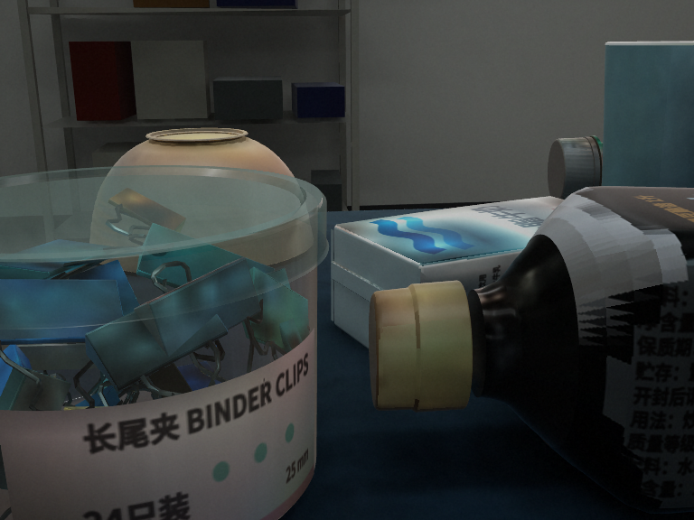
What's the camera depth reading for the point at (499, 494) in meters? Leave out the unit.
0.181
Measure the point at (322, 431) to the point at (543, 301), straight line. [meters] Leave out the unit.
0.076
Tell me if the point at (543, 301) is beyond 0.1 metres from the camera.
Yes
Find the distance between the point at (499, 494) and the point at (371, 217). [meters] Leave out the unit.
0.298
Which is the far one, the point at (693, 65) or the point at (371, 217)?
point at (371, 217)
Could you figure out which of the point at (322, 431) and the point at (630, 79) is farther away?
point at (630, 79)
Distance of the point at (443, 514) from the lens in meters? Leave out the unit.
0.174
